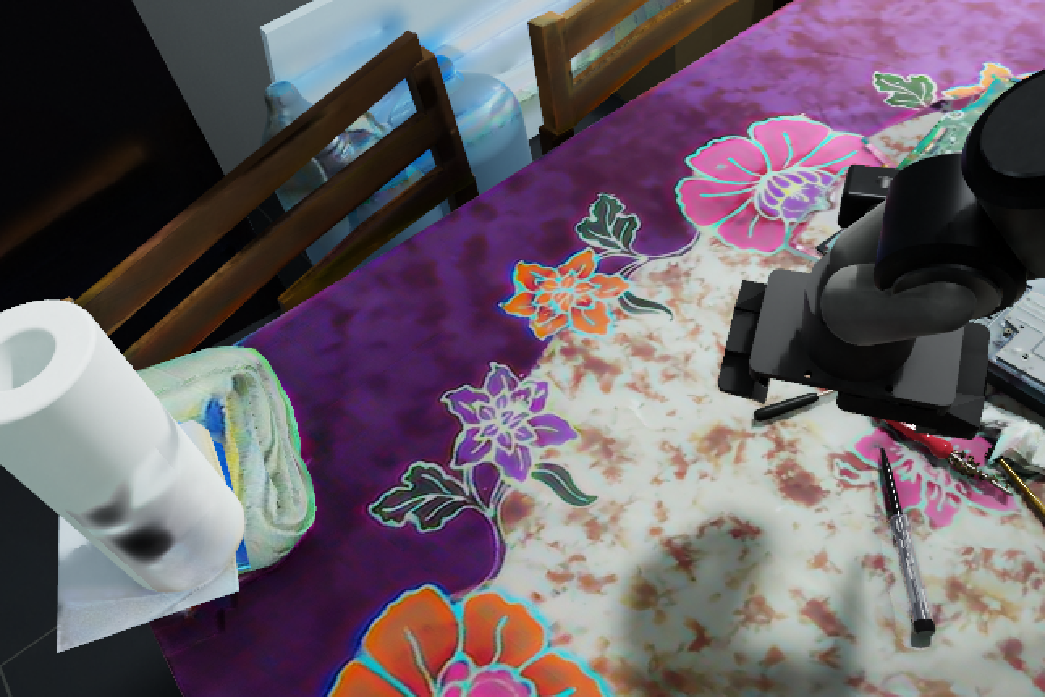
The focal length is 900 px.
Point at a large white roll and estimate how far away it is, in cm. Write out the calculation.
Location: (60, 364)
Edge pixels: (48, 505), (148, 389)
Span in pixels = sqrt((148 - 48)^2 + (505 - 389)^2) = 153 px
True span: about 8.5 cm
Depth = focal length * true span / span in pixels = 900 * 8.5 / 153 = 50.0 cm
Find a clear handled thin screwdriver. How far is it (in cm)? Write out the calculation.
Location: (906, 552)
Edge pixels: (881, 447), (926, 636)
Span in pixels = sqrt((926 - 881)^2 + (636 - 447)^2) = 194 px
True span: about 13.3 cm
Depth = focal length * true span / span in pixels = 900 * 13.3 / 194 = 61.7 cm
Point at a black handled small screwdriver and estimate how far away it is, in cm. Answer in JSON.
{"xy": [778, 411], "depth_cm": 65.5}
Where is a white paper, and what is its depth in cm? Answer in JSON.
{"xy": [99, 615], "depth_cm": 59.9}
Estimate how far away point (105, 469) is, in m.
0.499
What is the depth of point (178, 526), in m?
0.562
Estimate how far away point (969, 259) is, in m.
0.348
